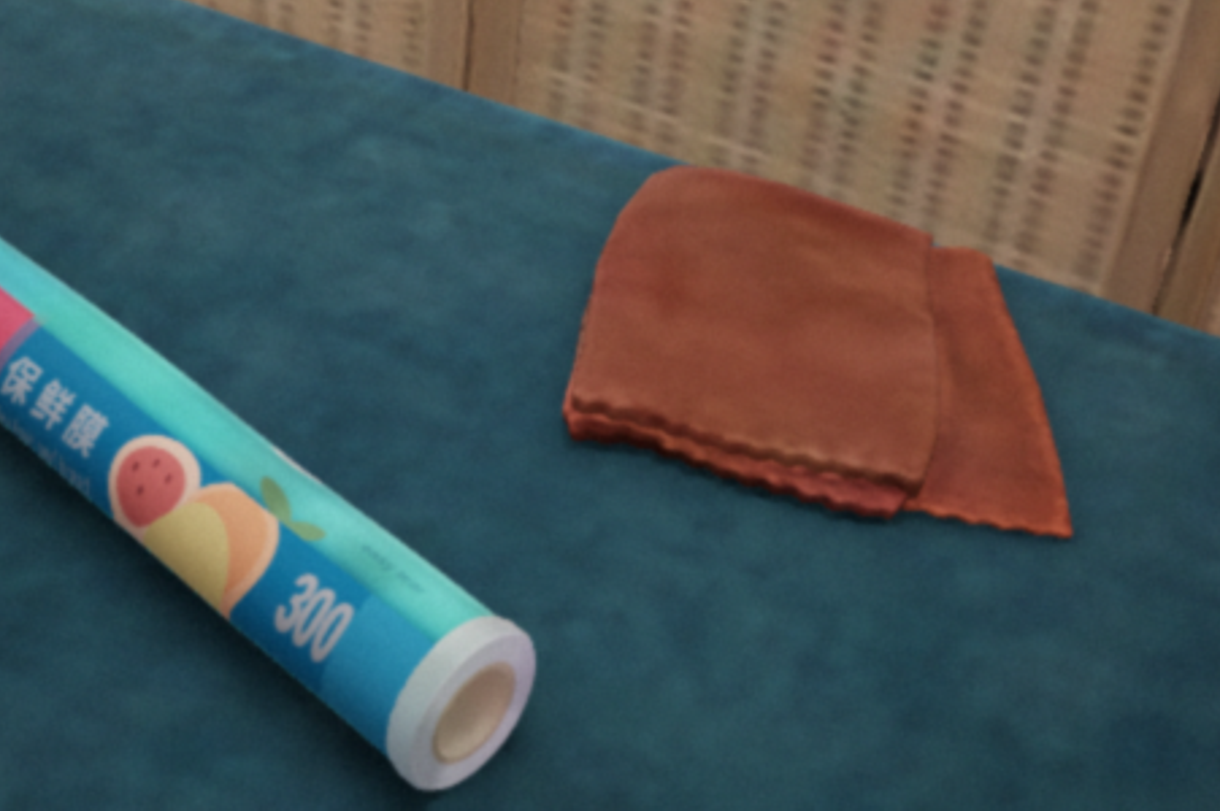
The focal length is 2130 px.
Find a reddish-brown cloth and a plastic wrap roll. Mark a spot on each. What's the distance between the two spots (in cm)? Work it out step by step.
Reddish-brown cloth: at (829, 387), depth ≈ 71.0 cm
Plastic wrap roll: at (215, 514), depth ≈ 60.2 cm
Difference in the image plane ≈ 19.7 cm
Depth difference = 71.0 - 60.2 = 10.8 cm
Distance = sqrt(difference in the image plane^2 + depth difference^2) = sqrt(19.7^2 + 10.8^2) = 22.5 cm
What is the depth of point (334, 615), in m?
0.572
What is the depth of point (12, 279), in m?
0.679
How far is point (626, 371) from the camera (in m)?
0.712
